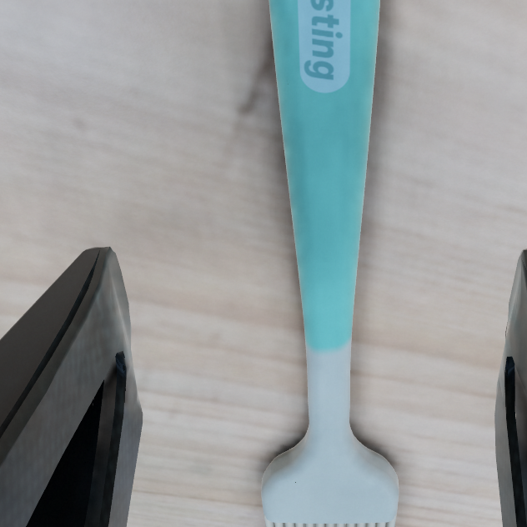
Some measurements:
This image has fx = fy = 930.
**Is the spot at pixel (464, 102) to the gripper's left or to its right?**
Confirmed: right.

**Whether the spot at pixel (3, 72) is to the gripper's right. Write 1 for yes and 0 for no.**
0

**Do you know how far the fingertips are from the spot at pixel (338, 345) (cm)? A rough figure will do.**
7 centimetres, roughly.

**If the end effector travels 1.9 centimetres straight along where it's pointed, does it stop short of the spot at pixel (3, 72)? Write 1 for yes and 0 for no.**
1

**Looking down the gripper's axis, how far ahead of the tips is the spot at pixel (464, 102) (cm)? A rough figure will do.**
4 centimetres forward.

